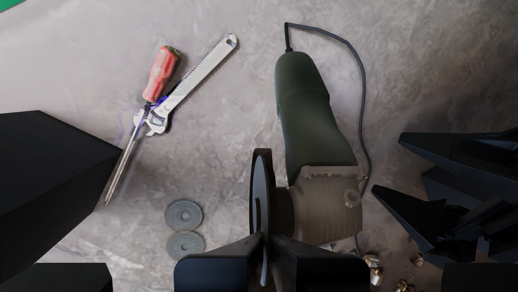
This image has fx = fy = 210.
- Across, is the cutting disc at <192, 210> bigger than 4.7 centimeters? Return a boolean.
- true
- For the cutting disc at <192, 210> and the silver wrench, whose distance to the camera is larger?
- the cutting disc
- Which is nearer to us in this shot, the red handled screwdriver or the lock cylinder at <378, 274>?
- the red handled screwdriver
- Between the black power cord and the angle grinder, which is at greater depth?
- the black power cord
